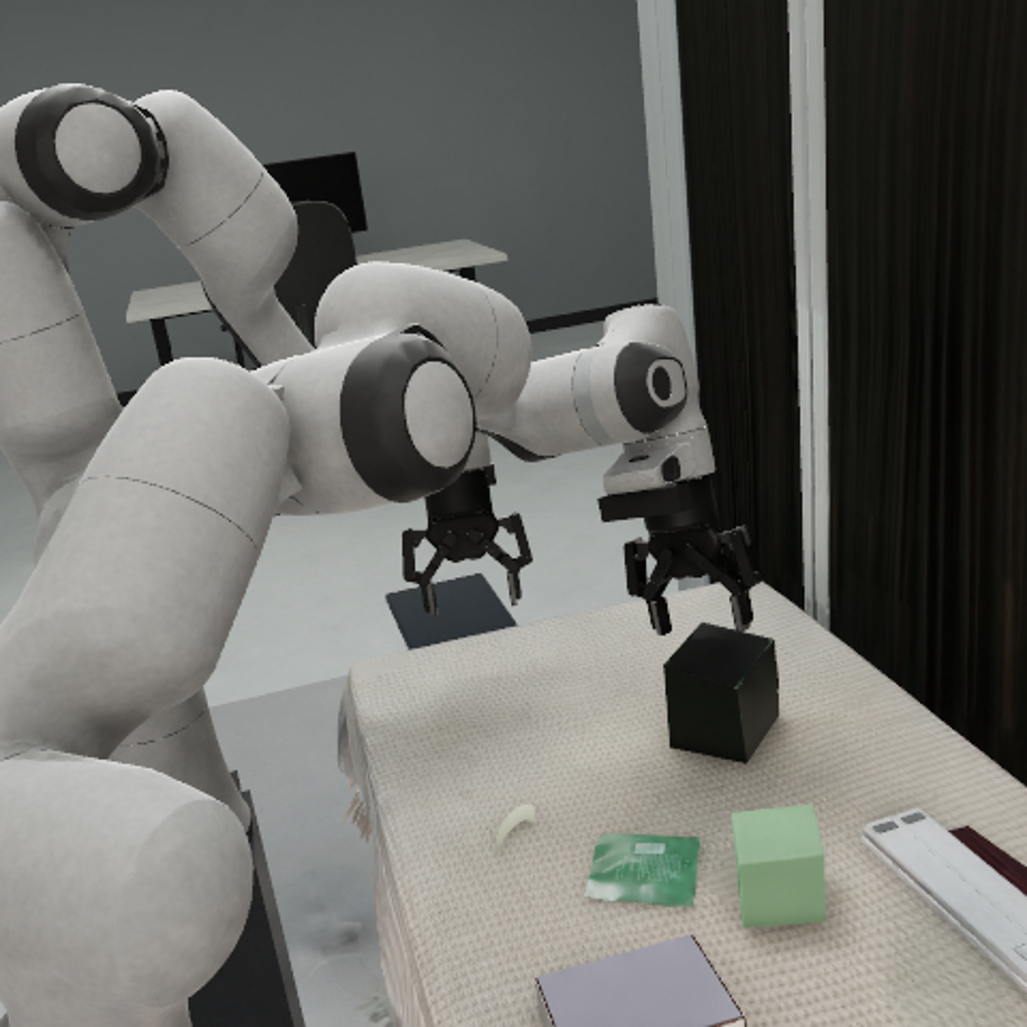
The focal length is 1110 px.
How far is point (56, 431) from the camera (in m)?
0.936
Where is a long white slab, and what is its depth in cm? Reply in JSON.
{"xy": [985, 903], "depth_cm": 90.1}
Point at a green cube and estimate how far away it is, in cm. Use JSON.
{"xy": [796, 882], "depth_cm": 91.2}
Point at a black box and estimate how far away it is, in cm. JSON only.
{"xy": [704, 694], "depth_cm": 113.8}
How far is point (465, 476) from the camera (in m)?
1.231
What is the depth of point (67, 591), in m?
0.573
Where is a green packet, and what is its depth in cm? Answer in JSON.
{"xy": [649, 865], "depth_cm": 100.6}
